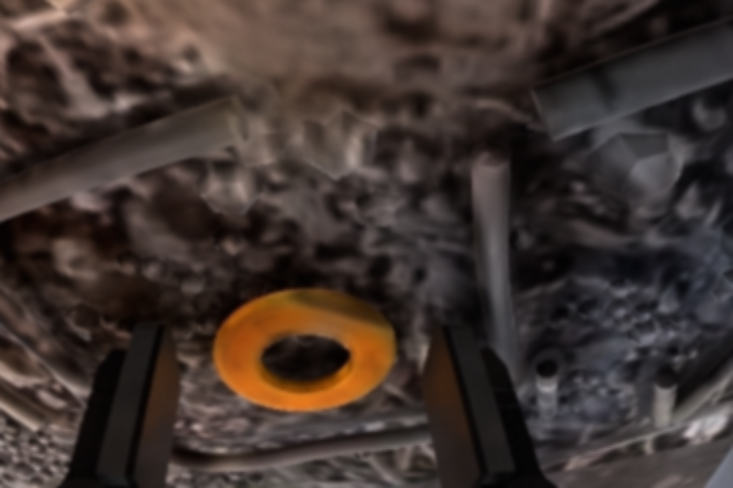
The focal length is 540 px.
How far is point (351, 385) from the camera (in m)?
0.124
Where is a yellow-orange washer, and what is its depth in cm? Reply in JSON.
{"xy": [349, 322], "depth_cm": 10.9}
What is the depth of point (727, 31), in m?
0.047
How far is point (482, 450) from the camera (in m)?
0.086
